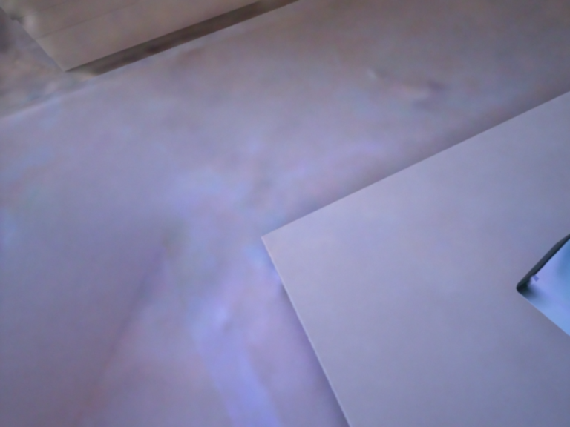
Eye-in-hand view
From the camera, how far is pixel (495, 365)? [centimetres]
About 12.0 cm

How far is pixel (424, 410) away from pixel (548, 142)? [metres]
About 0.091 m

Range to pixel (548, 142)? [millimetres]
About 142 mm

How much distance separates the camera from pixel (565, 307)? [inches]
About 3.8 in

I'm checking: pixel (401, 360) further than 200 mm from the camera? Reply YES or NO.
NO

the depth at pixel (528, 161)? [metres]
About 0.140 m

